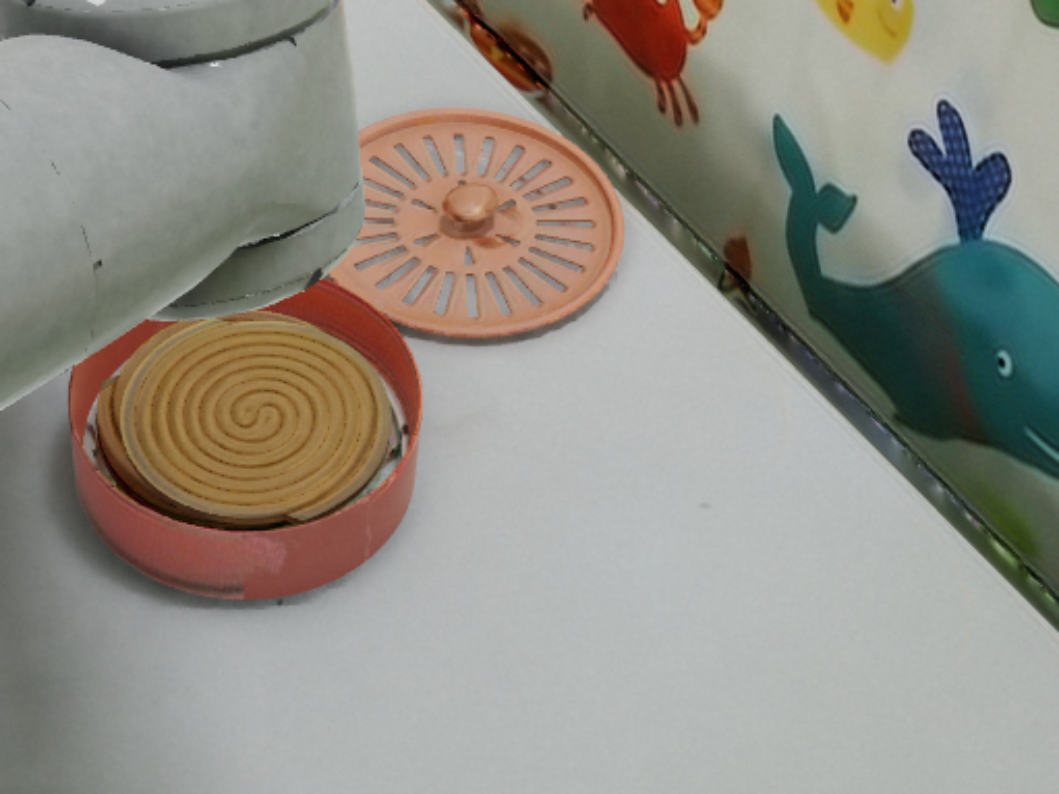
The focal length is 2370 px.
the brown mosquito coil @ 251,430 breadth: 5 inches
the pink slotted lid camera depth: 47 inches
distance camera to the brown mosquito coil @ 251,430: 42 inches
